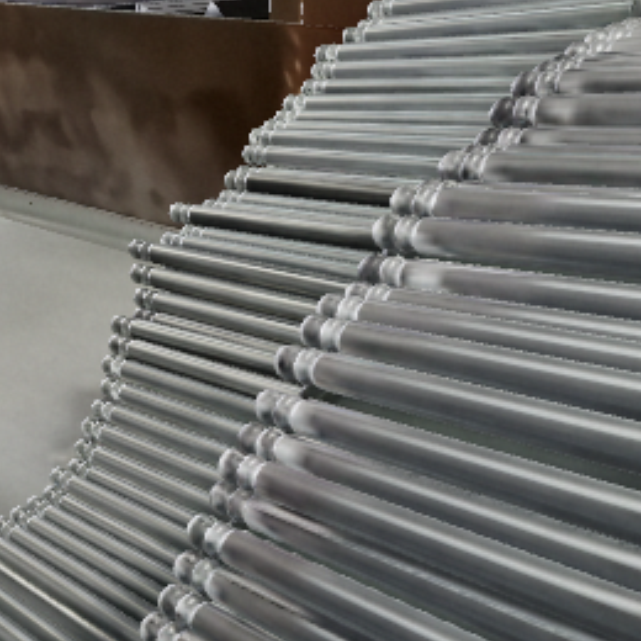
Measured from the camera, the surface at column 595, row 23 is forty-eight centimetres away.
Measured from the camera, the steel rod near column 218, row 220 is forty-seven centimetres away.
Measured from the camera, the surface at column 57, row 400 is fifty-nine centimetres away.
Measured from the camera, the surface at column 80, row 573 is thirty-nine centimetres away.
Measured from the camera, the surface at column 146, row 501 is forty-three centimetres away.
Measured from the camera, the surface at column 521, row 223 is twenty-six centimetres away.
The vector from the surface at column 595, row 23 to the steel rod near column 218, row 220 has a length of eighteen centimetres.
Between the surface at column 205, row 388 and the surface at column 176, row 218, the one that lies farther from the camera is the surface at column 176, row 218.
